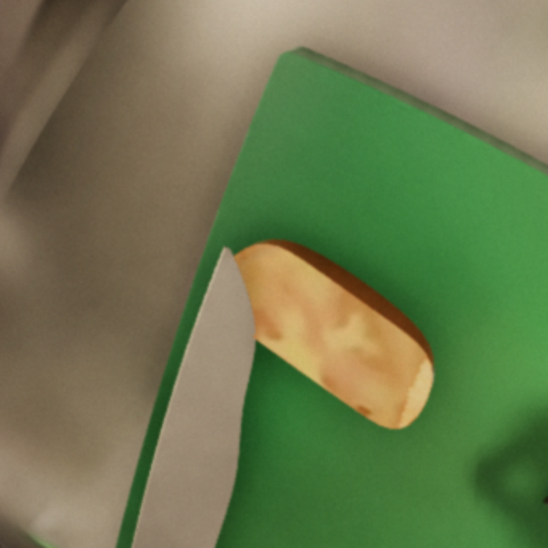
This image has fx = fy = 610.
Is the kitchen knife located at (x=211, y=433) at less than 3.8 inches from the camera? (yes/no)
Answer: no
Which is the far one, the surface at (x=515, y=429) or the tomato slice located at (x=396, y=359)?
Answer: surface at (x=515, y=429)
How much larger is the depth of the surface at (x=547, y=495) than that of the surface at (x=362, y=240) (inches)?
Answer: 1.0
What distance separates the surface at (x=248, y=224) from the camera (inches)?
Answer: 6.5
I'm wondering how far the kitchen knife located at (x=211, y=433) is from the tomato slice located at (x=396, y=359). Report lengths in inches.
Answer: 2.7
Between the surface at (x=510, y=306) and the surface at (x=397, y=452), which is further from where the shot was taken?
Answer: surface at (x=397, y=452)
is the surface at (x=344, y=511) closer than 20 inches to the camera
(yes/no)
Answer: yes
what's the real distance the surface at (x=344, y=511) to the surface at (x=547, y=495)
Report lengths in inches.
Answer: 2.9
